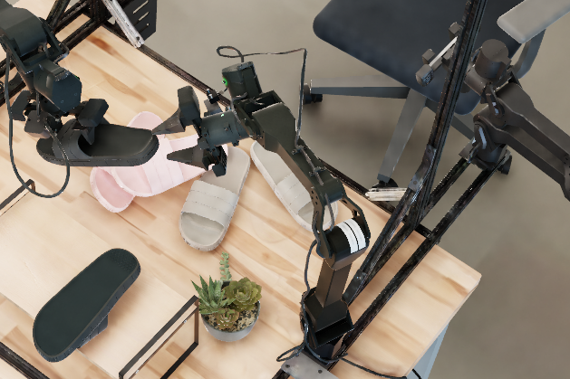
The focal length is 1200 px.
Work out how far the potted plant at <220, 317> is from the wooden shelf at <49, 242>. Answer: Straight-line distance, the potted plant at <220, 317> to the wooden shelf at <49, 242>: 0.34 m.
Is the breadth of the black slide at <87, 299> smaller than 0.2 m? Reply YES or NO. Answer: YES
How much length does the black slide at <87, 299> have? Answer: Measured along its longest side, the black slide at <87, 299> is about 0.23 m.
